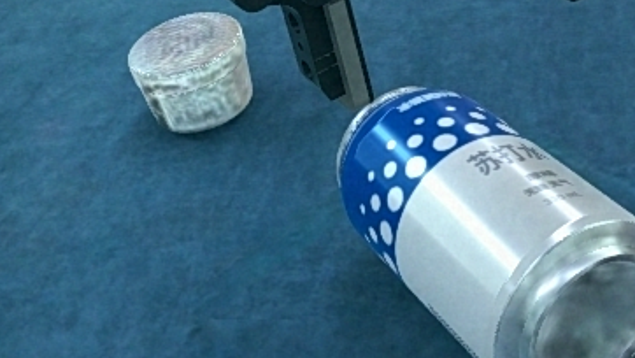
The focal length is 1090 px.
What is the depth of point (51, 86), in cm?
59.7
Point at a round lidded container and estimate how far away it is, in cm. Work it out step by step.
Position in the image: (230, 99)
Edge pixels: (154, 117), (250, 84)
Size in pixels = √((250 - 154)² + (117 - 84)²) = 102 px
Physical size ≈ 4.9 cm
Distance = focal length × physical size / size in pixels = 1090 × 4.9 / 102 = 52.4 cm
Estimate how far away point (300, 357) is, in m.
0.38
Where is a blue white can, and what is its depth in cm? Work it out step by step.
Position in the image: (449, 209)
Edge pixels: (426, 305), (565, 166)
Size in pixels = √((565 - 426)² + (305 - 166)²) = 197 px
Physical size ≈ 6.2 cm
Distance = focal length × physical size / size in pixels = 1090 × 6.2 / 197 = 34.3 cm
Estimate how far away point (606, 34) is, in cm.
50.6
